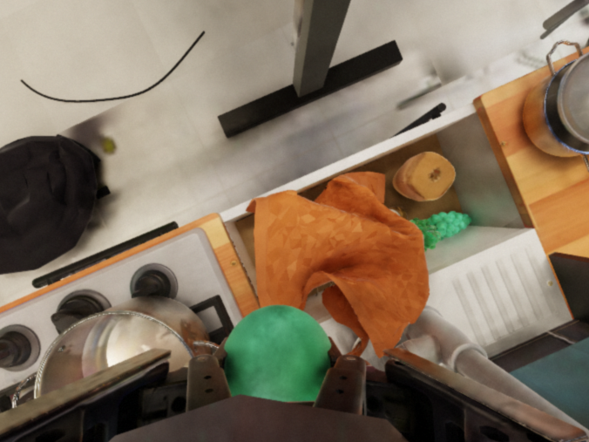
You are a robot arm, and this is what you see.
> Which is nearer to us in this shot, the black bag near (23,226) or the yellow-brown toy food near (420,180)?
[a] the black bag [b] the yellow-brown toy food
b
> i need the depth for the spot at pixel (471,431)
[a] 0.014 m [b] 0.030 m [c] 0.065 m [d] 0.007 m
c
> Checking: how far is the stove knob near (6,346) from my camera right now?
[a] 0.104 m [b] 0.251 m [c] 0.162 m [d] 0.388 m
b
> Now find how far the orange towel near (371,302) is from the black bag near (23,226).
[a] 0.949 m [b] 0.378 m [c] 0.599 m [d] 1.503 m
a
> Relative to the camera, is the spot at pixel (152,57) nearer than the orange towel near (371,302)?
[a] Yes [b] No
b
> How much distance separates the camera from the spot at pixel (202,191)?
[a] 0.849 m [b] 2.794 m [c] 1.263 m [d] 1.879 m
a
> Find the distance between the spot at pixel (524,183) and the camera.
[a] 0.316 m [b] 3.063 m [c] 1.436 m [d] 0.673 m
a
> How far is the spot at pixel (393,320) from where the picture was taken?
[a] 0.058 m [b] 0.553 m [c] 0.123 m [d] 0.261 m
d
